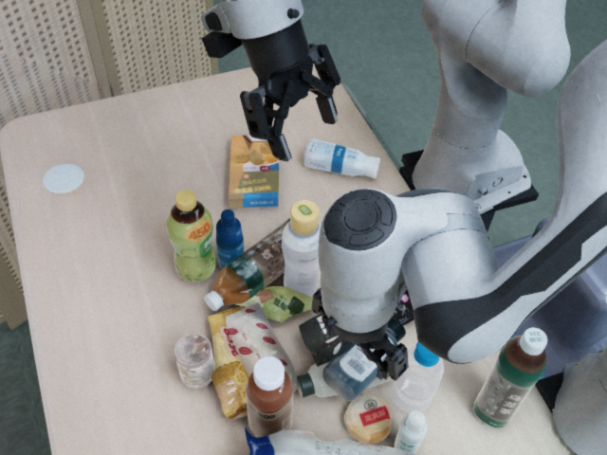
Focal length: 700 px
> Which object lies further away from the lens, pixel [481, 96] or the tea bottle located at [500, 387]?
Pixel [481, 96]
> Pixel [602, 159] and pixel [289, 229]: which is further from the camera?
Pixel [289, 229]
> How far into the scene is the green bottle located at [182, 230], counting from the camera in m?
1.050 metres
